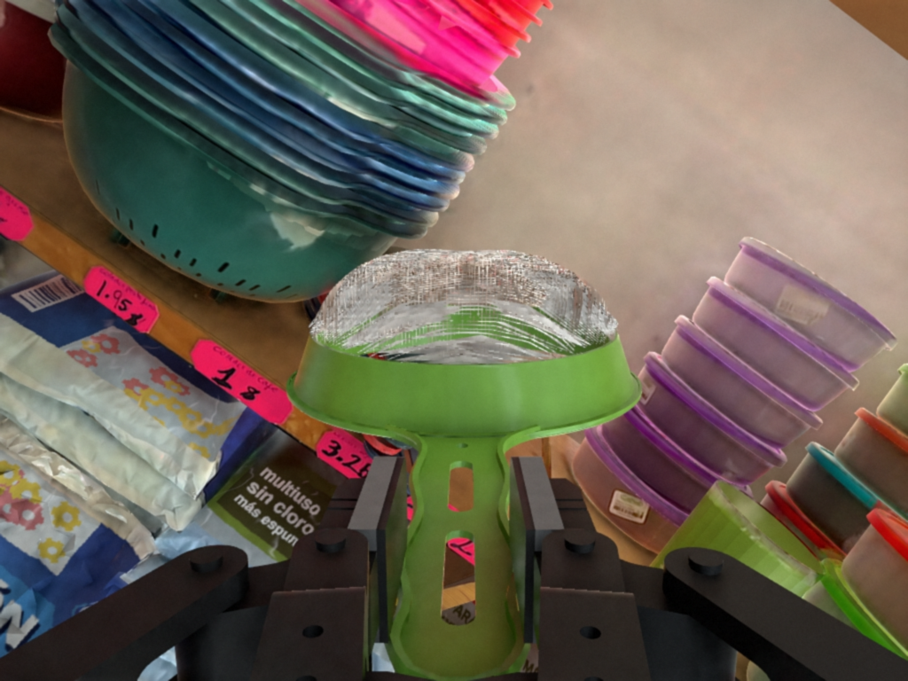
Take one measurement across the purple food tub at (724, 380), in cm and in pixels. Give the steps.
Physical size ≈ 11.4 cm
Edges: (666, 344), (793, 441)
Size in the image = √((793 - 666)² + (441 - 344)²) = 160 px
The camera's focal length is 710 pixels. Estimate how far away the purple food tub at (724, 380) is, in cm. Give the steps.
Distance = focal length · physical size / size in the image = 710 · 11.4 / 160 = 50.6 cm
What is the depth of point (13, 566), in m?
0.449
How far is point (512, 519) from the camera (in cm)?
15.3
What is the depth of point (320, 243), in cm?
39.5
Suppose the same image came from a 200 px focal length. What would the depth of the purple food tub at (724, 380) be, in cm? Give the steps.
Distance = focal length · physical size / size in the image = 200 · 11.4 / 160 = 14.2 cm
